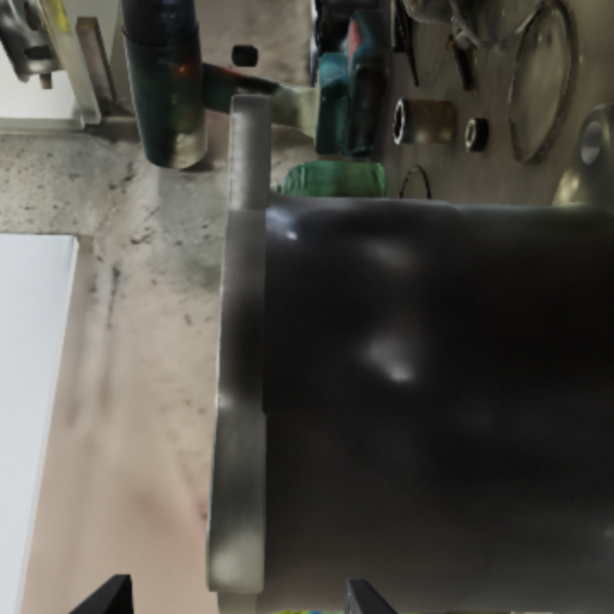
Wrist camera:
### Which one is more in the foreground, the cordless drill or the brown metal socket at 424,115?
brown metal socket

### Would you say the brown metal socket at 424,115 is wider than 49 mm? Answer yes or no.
no

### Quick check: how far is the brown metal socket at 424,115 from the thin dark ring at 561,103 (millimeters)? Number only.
126

